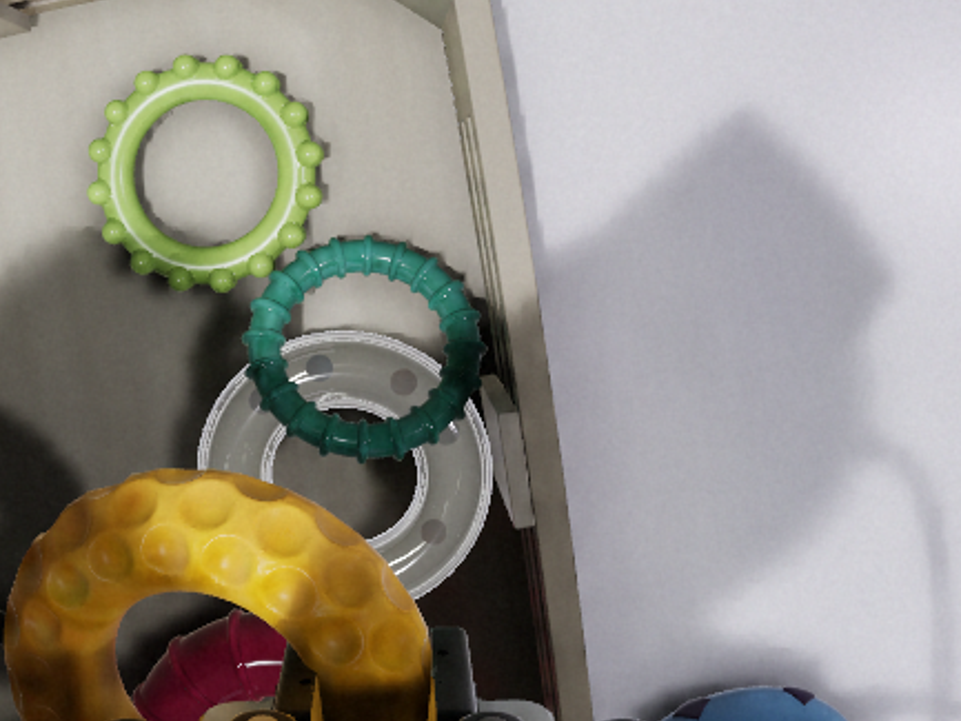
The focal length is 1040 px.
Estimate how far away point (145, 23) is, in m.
0.293
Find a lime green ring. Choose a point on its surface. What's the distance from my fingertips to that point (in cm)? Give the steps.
Where the fingertips would meet: at (378, 673), depth ≈ 19.4 cm
Lime green ring: at (300, 180), depth ≈ 28.5 cm
Ahead = object depth - fingertip depth = 28.5 - 19.4 = 9.1 cm
Right of the fingertips ≈ -2.2 cm
Down from the fingertips ≈ -10.3 cm
Total distance = sqrt(ahead^2 + right^2 + down^2) = sqrt(9.1^2 + (-2.2)^2 + (-10.3)^2) = 13.9 cm
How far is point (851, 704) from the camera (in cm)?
31.3
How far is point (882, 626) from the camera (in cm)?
31.1
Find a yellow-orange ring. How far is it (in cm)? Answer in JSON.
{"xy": [360, 635], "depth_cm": 16.9}
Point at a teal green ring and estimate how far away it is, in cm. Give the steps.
Position in the image: (451, 296)
Edge pixels: (248, 328), (479, 369)
Apparent size = sqrt((479 - 248)^2 + (369 - 328)^2) = 235 px
True size ≈ 6.2 cm
Depth = focal length * true size / apparent size = 1040 * 6.2 / 235 = 27.4 cm
